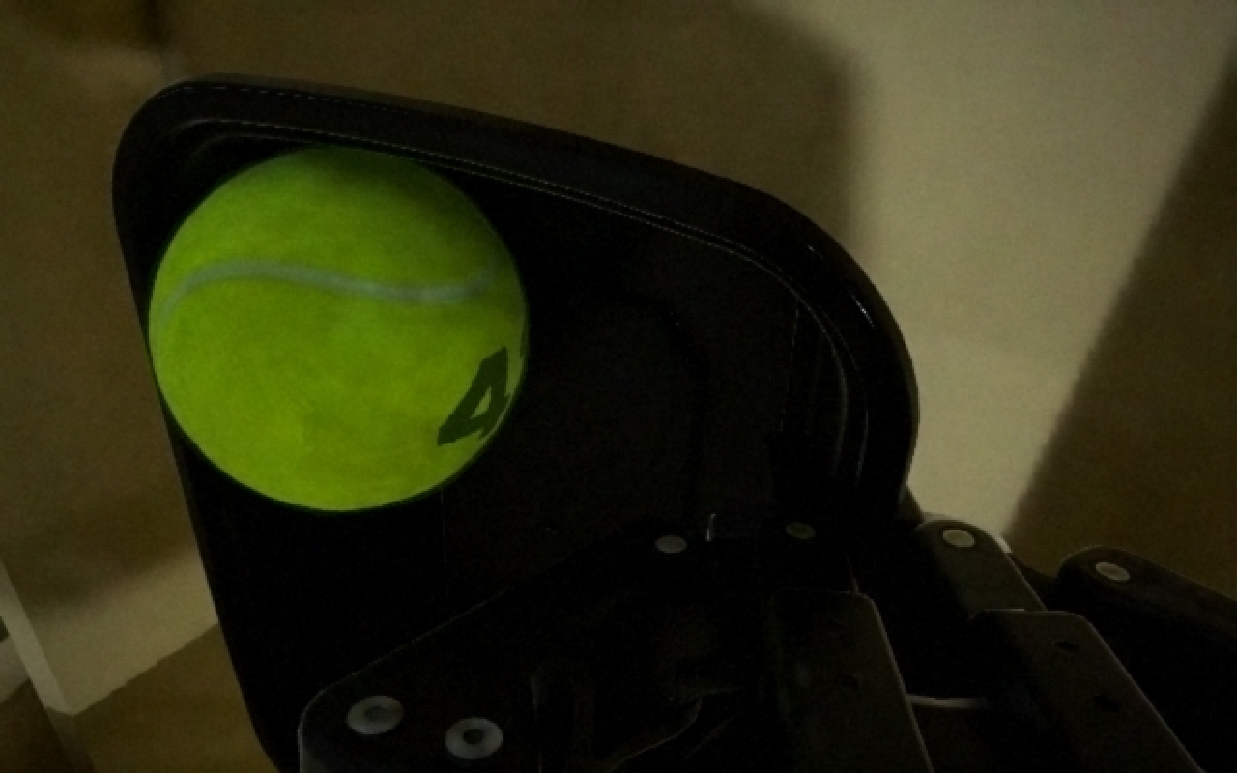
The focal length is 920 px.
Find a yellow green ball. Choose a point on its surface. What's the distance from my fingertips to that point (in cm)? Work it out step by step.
Where the fingertips would meet: pixel (817, 476), depth ≈ 17.3 cm
Yellow green ball: pixel (310, 261), depth ≈ 14.1 cm
Ahead = object depth - fingertip depth = 14.1 - 17.3 = -3.2 cm
Right of the fingertips ≈ -8.4 cm
Down from the fingertips ≈ -3.6 cm
Distance = √(ahead² + right² + down²) = √((-3.2)² + (-8.4)² + (-3.6)²) = 9.7 cm
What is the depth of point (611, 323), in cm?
18.6
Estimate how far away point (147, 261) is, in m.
0.17
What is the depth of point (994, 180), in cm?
19.4
